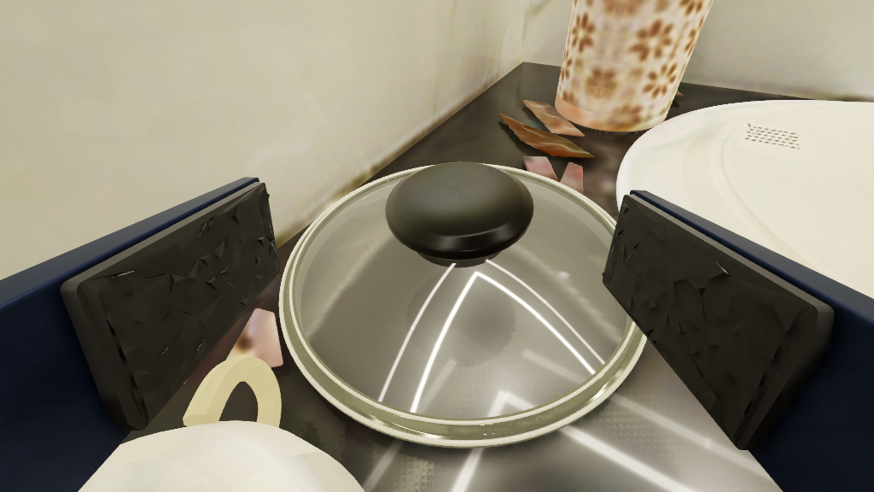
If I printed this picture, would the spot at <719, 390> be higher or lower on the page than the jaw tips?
In the picture, the spot at <719, 390> appears lower than the jaw tips.

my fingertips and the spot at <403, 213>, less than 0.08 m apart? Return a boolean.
true

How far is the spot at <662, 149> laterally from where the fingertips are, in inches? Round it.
It comes to 5 in right.

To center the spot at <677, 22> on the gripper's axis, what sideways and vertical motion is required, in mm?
Move 135 mm right and 68 mm up.

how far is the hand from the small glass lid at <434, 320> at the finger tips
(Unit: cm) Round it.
It's 4 cm.

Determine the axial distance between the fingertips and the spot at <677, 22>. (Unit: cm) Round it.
Roughly 15 cm.

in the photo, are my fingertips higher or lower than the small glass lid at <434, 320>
The fingertips are higher in the photo.

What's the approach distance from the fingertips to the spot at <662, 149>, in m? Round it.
Roughly 0.14 m ahead of the tips.

